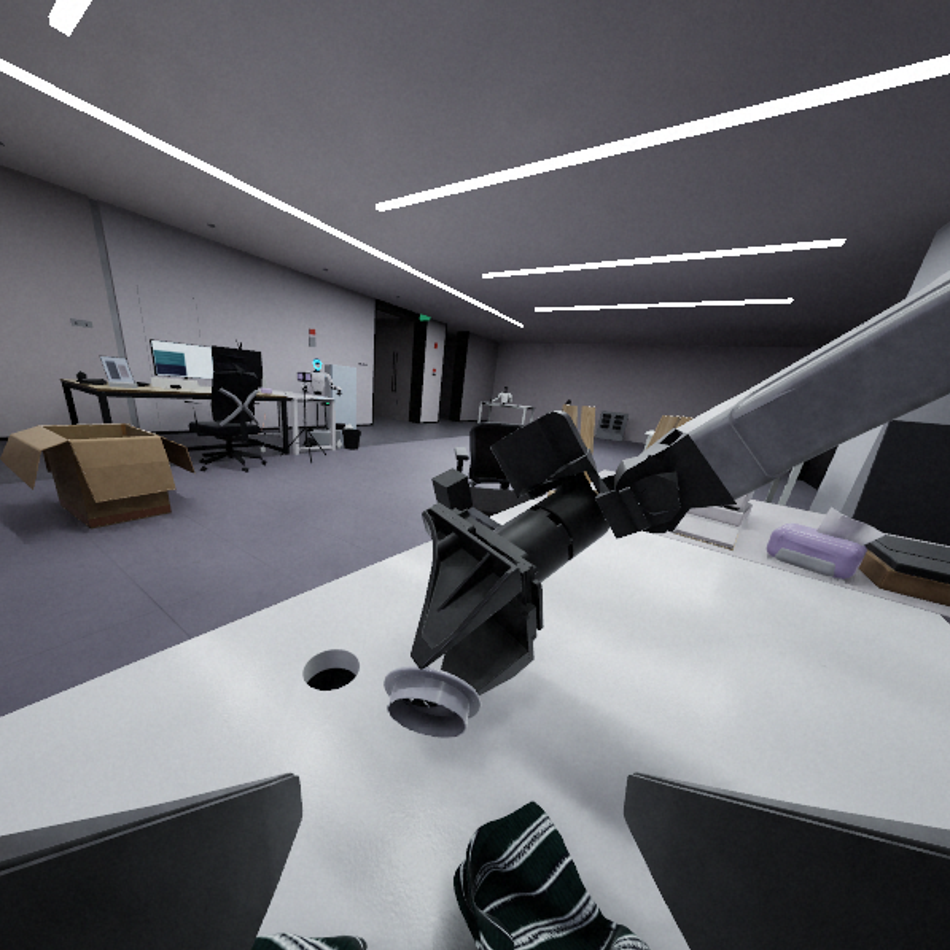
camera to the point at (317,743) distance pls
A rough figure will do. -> approximately 27 centimeters
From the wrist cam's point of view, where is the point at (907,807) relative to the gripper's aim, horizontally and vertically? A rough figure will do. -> right: 34 centimeters, down: 19 centimeters
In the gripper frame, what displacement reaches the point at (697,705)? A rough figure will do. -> right: 24 centimeters, down: 17 centimeters, forward: 23 centimeters
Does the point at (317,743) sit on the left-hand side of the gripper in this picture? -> yes
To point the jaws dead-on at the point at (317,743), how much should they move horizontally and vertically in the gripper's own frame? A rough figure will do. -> left: 10 centimeters, down: 15 centimeters
